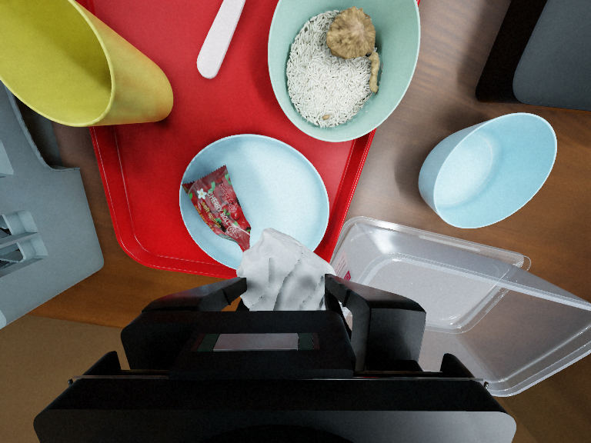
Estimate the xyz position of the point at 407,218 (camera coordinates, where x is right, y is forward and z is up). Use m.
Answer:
(0.164, 0.258, 0.005)

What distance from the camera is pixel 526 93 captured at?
0.637 ft

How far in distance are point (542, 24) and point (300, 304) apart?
0.347 m

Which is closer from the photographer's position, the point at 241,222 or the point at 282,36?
the point at 282,36

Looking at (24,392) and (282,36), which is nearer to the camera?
(282,36)

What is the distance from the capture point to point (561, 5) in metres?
0.166

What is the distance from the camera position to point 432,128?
21.1cm

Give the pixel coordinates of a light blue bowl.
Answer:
(465, 176)

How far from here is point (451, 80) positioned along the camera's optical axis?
7.53 inches

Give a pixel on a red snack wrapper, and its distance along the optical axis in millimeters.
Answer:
(212,201), 223 millimeters

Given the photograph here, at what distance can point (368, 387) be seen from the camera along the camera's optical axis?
1.59 inches

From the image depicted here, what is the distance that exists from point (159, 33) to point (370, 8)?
0.194 meters

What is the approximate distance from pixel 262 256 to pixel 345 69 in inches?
7.45

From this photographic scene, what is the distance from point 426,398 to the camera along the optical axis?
3.9cm

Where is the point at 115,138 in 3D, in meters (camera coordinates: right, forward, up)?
(-0.207, 0.204, 0.096)

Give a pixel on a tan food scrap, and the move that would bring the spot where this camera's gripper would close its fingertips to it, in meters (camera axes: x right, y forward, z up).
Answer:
[374, 56], offset (0.077, 0.023, 0.200)

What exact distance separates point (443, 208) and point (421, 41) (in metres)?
0.192

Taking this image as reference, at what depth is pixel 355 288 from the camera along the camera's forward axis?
86 millimetres

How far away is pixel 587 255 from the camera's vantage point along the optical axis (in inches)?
11.52

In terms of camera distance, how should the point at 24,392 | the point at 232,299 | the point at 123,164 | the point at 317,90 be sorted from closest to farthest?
the point at 232,299, the point at 317,90, the point at 123,164, the point at 24,392
